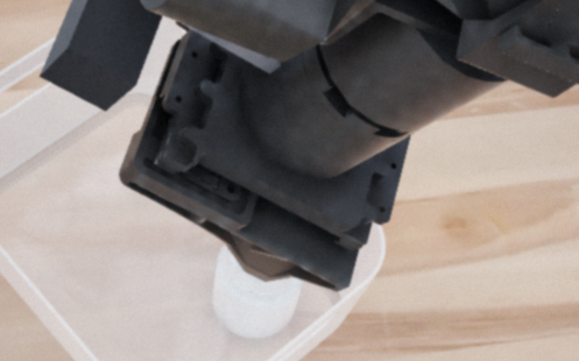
1. I need the depth offset of the point at (x=515, y=185) relative to the point at (x=463, y=103), please.
Close to 29.2 cm.
2. Camera-to-white pill bottle located at (x=232, y=304) range?
Approximately 62.1 cm.
3. What's the distance from my viewpoint to the point at (x=428, y=232)?
About 69.2 cm from the camera.
4. What's the straight distance from the white pill bottle located at (x=232, y=304) over to the point at (x=515, y=185)?
Around 18.4 cm, point to point.
5. Which is nearer in depth, the point at (x=433, y=235) or the point at (x=63, y=70)?
That's the point at (x=63, y=70).
